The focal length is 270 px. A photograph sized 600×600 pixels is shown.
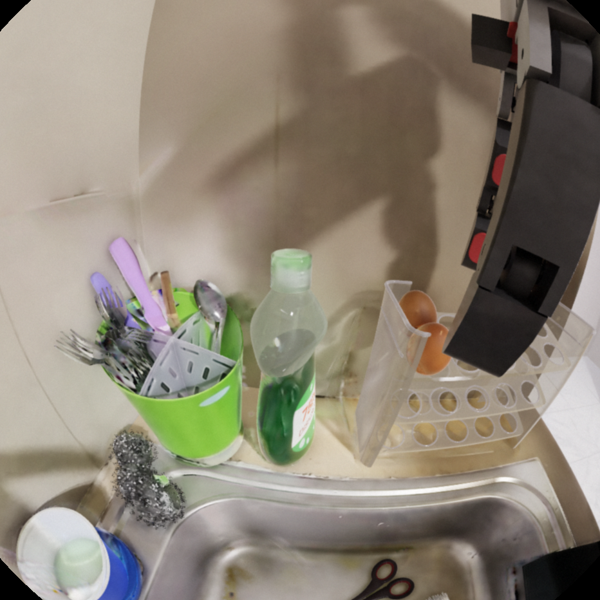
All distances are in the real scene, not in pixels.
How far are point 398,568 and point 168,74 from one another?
2.404 feet

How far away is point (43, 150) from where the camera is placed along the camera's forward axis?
13.7 cm

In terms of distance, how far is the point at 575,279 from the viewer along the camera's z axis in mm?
269

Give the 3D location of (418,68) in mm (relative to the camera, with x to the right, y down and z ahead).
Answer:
(129, -249, 202)

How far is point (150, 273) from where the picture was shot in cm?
34.4

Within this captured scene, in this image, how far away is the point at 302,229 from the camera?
0.298 m

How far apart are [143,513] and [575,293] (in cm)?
62.7

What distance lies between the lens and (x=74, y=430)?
19.9cm

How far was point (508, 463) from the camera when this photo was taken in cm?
25.2

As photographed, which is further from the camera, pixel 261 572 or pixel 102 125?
pixel 261 572

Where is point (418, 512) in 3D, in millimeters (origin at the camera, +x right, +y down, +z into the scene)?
(136, 246, 230)

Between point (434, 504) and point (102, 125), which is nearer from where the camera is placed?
point (102, 125)

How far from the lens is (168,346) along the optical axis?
0.252m

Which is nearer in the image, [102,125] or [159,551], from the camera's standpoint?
[159,551]

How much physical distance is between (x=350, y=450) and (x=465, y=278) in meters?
0.258

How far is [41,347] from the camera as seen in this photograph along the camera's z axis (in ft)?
0.551

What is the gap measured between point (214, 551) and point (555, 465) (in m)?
0.500

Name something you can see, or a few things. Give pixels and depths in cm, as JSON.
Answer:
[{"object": "cup", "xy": [88, 524], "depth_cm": 12.3}, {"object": "clear egg tray", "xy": [551, 364], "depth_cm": 21.2}, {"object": "scissors", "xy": [378, 581], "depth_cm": 22.5}, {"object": "steel wool scrubber", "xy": [162, 499], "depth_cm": 19.2}, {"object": "green utensil holder", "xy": [203, 425], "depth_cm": 23.0}, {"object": "green dish soap bottle", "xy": [291, 333], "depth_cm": 19.8}]
